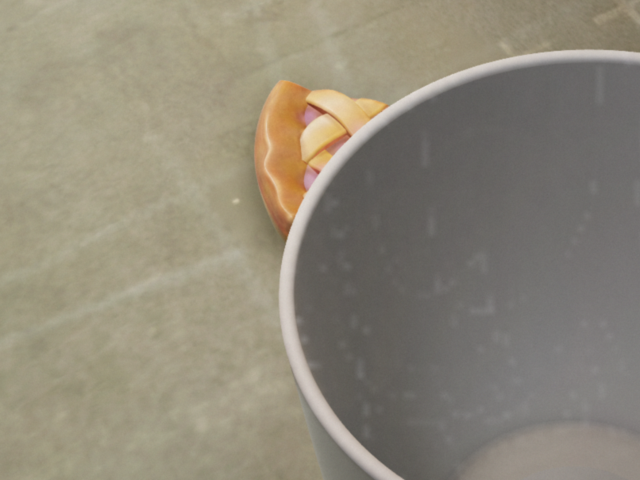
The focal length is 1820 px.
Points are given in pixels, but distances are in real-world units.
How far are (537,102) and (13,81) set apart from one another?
217 millimetres

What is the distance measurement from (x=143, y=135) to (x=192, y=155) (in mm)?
18

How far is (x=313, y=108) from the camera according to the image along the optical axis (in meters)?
0.53

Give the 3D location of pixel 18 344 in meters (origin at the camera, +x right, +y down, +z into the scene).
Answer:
(-0.082, 0.028, 0.497)

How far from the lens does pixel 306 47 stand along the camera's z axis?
0.56m

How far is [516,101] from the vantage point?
402mm

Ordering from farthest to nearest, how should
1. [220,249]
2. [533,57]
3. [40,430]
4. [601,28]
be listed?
[601,28], [220,249], [40,430], [533,57]

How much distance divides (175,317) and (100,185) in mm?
56

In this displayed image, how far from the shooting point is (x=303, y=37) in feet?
1.86

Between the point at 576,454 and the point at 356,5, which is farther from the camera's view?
the point at 356,5

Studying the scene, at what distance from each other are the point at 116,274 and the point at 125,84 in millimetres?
76

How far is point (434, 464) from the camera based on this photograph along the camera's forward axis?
448 millimetres

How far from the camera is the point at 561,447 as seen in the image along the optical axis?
0.46m

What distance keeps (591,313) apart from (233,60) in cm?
16.7

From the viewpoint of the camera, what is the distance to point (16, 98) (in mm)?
560

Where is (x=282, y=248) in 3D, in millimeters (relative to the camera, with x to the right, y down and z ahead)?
(-11, 2, 512)

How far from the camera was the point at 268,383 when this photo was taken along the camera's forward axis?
48.2 cm

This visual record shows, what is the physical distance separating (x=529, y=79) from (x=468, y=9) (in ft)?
0.58

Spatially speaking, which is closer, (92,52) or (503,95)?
(503,95)

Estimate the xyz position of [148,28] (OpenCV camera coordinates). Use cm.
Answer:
(-5.4, -6.7, 57.6)

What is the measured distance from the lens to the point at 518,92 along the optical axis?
40.0cm

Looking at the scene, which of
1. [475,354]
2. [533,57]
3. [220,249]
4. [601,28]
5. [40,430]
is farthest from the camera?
[601,28]

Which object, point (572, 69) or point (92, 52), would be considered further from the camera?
point (92, 52)
